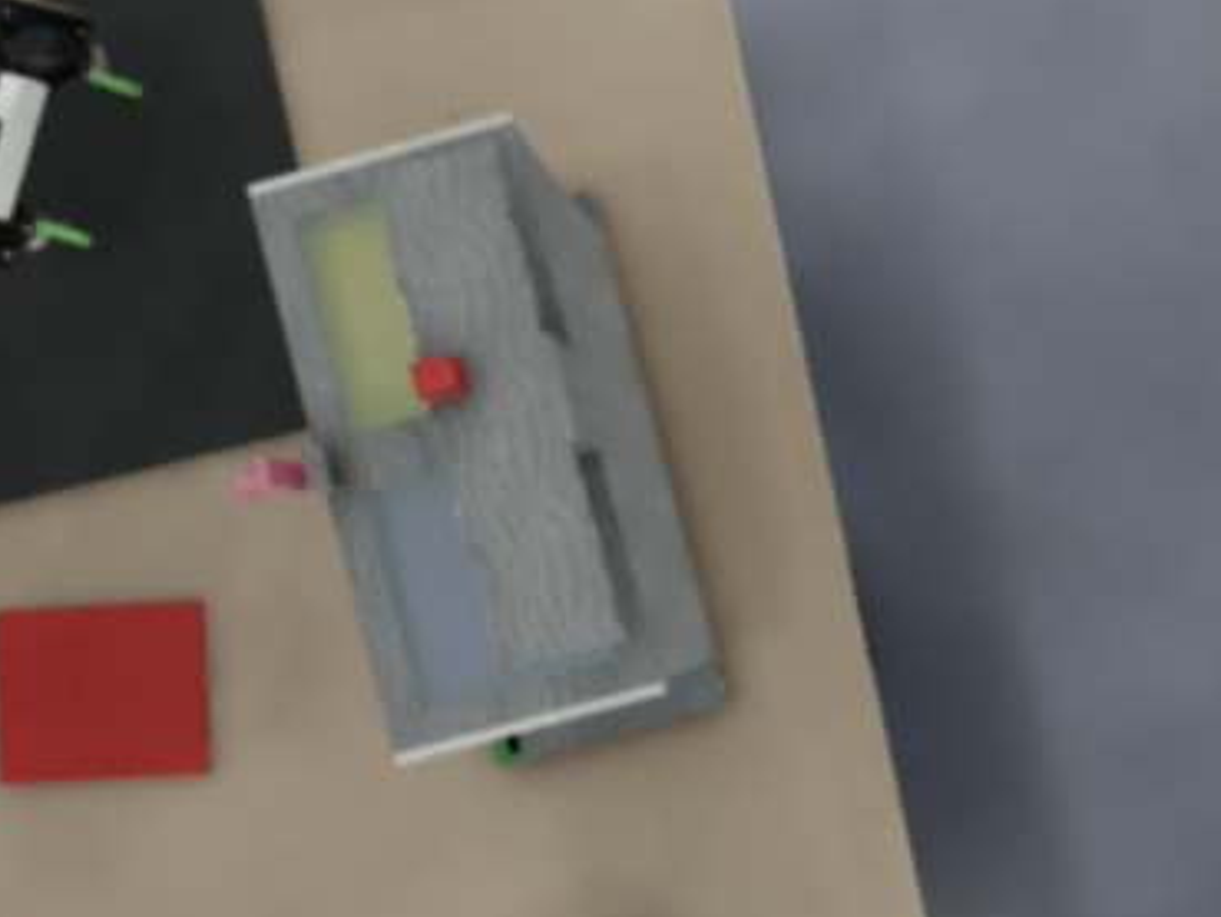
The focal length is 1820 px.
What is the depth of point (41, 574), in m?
1.183
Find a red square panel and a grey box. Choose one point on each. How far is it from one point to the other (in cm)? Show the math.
Red square panel: pixel (150, 683), depth: about 117.2 cm
Grey box: pixel (458, 369), depth: about 78.8 cm
Difference in the image plane: about 31.6 cm
Depth difference = 117.2 - 78.8 = 38.4 cm
Distance = sqrt(difference in the image plane^2 + depth difference^2) = sqrt(31.6^2 + 38.4^2) = 49.7 cm
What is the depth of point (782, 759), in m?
1.153
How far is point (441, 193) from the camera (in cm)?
80.9
